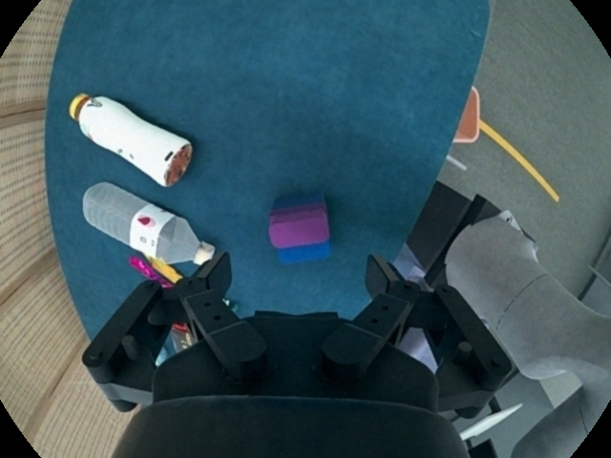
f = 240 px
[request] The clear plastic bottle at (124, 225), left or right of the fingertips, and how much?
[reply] 241mm left
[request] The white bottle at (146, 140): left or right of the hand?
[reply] left
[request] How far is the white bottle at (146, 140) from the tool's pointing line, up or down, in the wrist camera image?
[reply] 99mm up
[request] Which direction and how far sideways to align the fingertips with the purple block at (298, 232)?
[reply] 2mm left
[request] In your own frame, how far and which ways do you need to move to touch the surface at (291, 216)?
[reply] 9mm left, 5mm up, 112mm forward
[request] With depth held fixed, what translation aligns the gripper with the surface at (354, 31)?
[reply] 66mm right, 232mm up
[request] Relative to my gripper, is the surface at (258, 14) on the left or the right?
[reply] left
